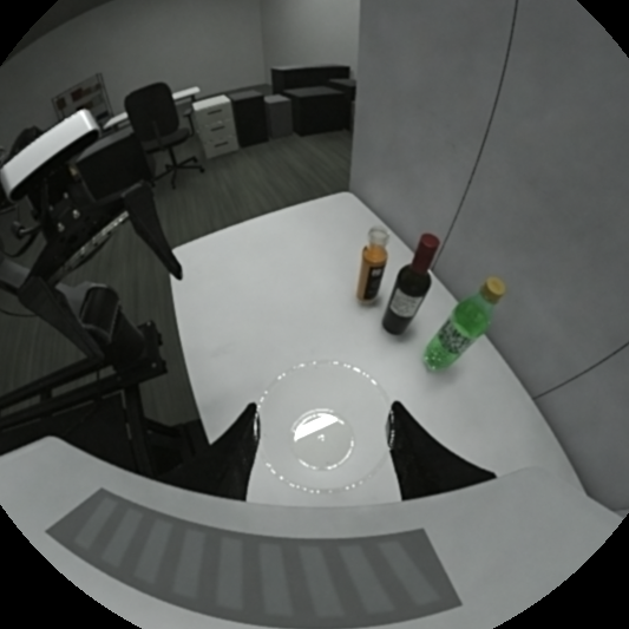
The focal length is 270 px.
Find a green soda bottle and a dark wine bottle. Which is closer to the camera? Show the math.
Green soda bottle: pixel (446, 342), depth: about 38.2 cm
Dark wine bottle: pixel (401, 318), depth: about 46.2 cm
Compare the depths: 38.2 < 46.2
Answer: green soda bottle
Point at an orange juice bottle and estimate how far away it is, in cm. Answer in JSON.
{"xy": [373, 275], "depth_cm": 48.9}
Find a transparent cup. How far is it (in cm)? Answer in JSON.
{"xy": [318, 426], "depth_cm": 19.9}
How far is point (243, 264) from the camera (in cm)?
64.0
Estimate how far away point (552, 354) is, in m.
0.343
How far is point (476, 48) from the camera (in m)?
0.249
